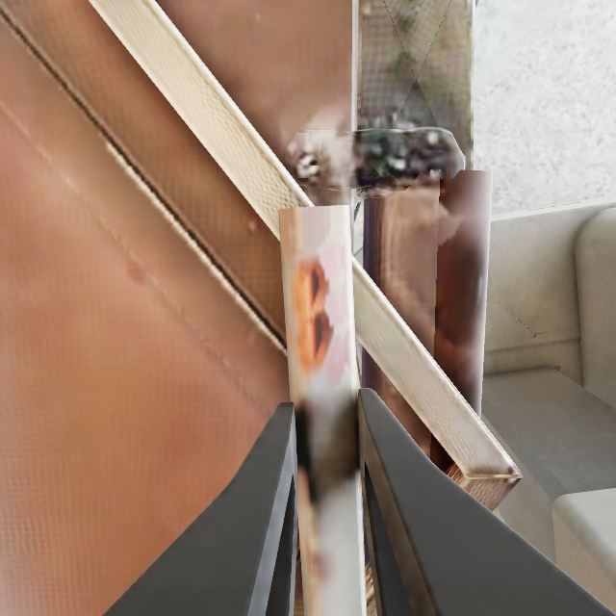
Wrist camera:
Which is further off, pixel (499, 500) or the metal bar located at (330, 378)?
pixel (499, 500)
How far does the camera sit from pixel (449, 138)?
5.4 inches
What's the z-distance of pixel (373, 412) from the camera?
3.8 inches
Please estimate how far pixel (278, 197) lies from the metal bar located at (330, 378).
1.9 inches
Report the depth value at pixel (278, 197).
5.0 inches
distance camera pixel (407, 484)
2.8 inches
